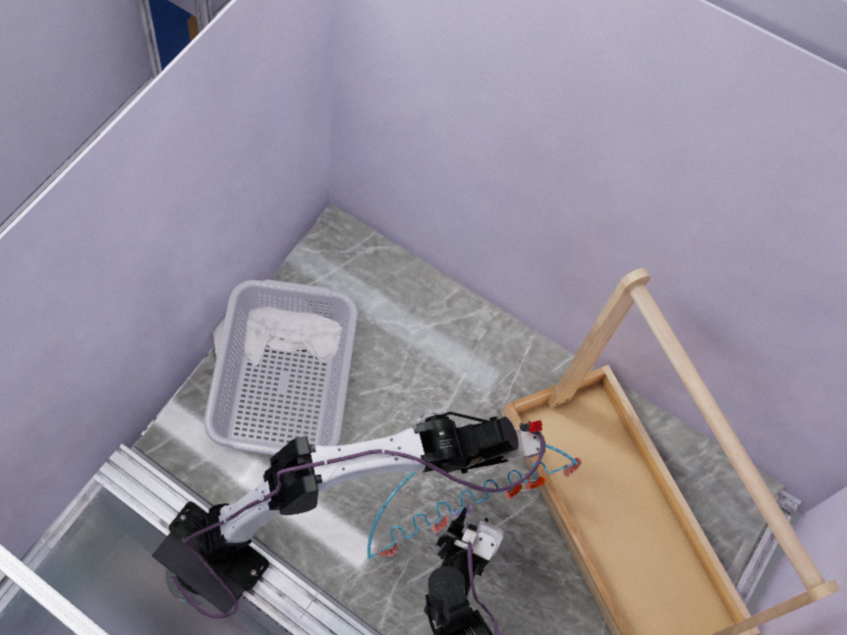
> Give your best guess for how wide the plastic basket is. Report lengths in m.
Approximately 0.27 m
> Between the plastic basket at (324,434) and the white cloth at (273,334), how far is it, in m?
Approximately 0.25 m
